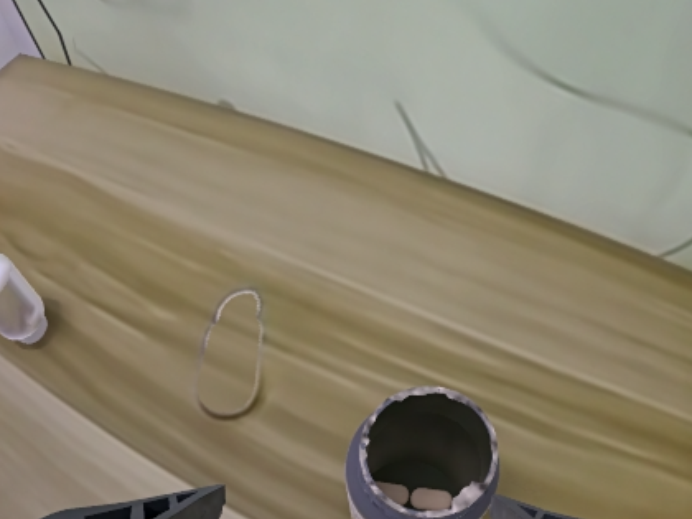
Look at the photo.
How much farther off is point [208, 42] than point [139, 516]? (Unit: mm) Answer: 281
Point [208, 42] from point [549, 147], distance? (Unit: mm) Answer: 234
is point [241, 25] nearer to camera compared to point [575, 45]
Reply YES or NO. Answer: NO
